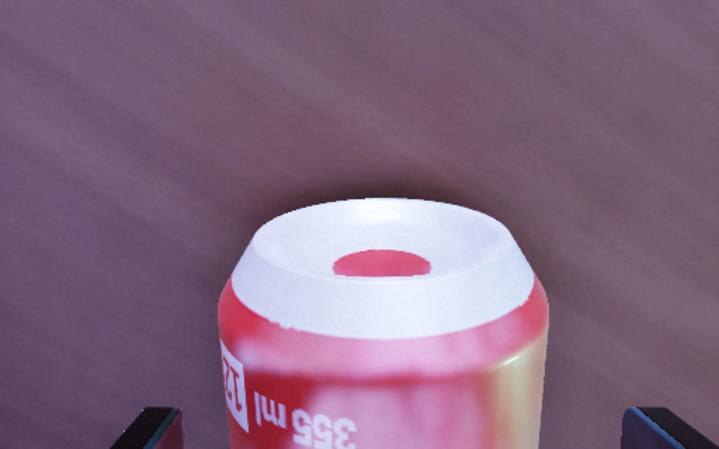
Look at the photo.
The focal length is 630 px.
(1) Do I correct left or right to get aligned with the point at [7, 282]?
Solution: Left.
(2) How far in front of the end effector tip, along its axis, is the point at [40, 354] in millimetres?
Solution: 30 mm.
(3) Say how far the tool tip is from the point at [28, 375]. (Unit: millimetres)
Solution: 102 mm.
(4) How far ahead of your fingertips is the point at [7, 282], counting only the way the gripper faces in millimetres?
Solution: 26 mm.
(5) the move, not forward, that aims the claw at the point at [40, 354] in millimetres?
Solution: Left by 93 mm / up by 6 mm.
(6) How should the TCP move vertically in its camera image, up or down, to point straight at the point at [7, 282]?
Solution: Up.
